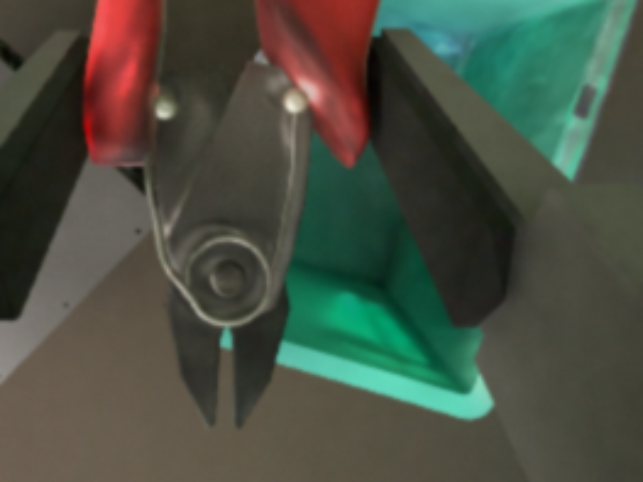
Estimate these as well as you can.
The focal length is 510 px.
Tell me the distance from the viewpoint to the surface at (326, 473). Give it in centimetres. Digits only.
158.6
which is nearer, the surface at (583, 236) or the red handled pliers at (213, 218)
surface at (583, 236)
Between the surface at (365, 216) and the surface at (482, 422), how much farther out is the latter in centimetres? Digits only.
105.3
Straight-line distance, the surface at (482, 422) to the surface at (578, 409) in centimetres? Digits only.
169.4
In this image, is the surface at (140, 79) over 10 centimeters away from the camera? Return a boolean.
false
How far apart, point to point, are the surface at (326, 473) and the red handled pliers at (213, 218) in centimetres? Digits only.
164.2
